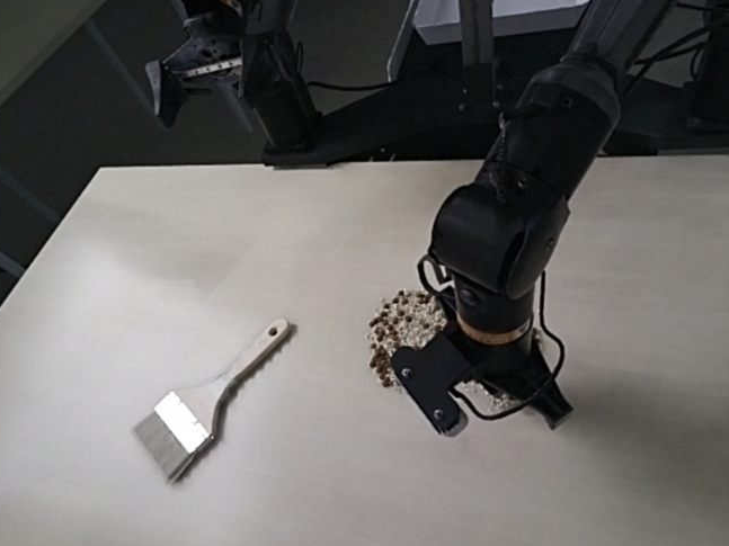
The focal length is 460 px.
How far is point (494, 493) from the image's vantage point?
41.7 cm

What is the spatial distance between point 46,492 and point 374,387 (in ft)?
1.420

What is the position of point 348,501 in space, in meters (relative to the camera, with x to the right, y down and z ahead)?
(-0.016, 0.241, 0.449)

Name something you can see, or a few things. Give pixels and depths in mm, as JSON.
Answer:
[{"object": "paint brush", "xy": [159, 440], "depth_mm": 540}]

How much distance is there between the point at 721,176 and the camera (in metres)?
0.571

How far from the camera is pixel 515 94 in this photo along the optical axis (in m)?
0.725

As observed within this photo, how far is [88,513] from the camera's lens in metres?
0.519

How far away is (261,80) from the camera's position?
0.573 metres

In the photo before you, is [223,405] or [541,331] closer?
[541,331]

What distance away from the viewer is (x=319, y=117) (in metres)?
0.811

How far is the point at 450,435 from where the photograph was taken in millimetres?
339

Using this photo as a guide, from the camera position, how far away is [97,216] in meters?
0.879

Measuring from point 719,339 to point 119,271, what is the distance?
82.7 cm

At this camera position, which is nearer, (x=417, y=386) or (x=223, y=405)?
(x=417, y=386)

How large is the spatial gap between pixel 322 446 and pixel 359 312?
0.177m

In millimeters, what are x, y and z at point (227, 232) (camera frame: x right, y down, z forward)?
(-218, -56, 756)

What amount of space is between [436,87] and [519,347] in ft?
1.845

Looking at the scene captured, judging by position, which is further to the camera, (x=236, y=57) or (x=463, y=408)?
(x=236, y=57)
